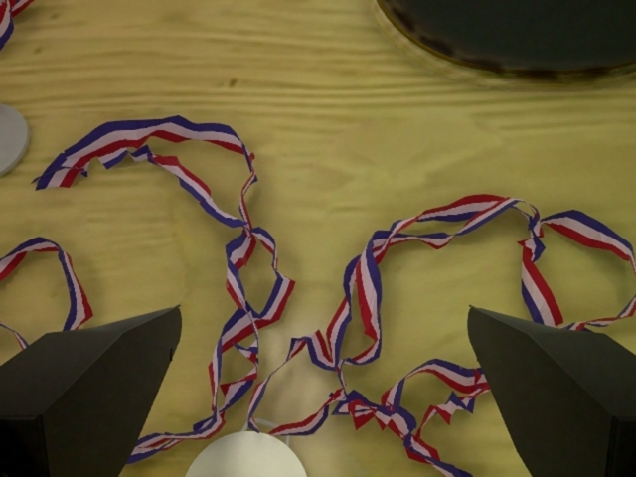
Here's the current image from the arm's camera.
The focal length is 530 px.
Input: Is distance camera to the surface at (601,391) smaller than 2 inches? Reply YES or NO.
Output: NO
Input: Is the distance from the camera to the surface at (56,175) greater than the distance to the surface at (30,2)? Reply YES or NO.
Output: NO
Input: How far back from the lens is the surface at (533,391) in inches?
Output: Close to 3.1 inches.
Input: Estimate the distance from the camera to the surface at (362,285). In inches, please.
Output: About 6.6 inches.
Input: Work out how far the surface at (502,33) is from the camera's viewpoint. In inches, please.
Output: I'd say 8.7 inches.
Input: please estimate depth for the surface at (110,457)
In inches, please.
Output: 3.0 inches, roughly.
Input: How far would I have to move to get from the surface at (601,391) to the surface at (30,2) in a straight line in inches?
Output: Straight line: 10.9 inches.
Input: need distance the surface at (533,391) to the surface at (110,457)
In inches, please.
Output: I get 2.5 inches.
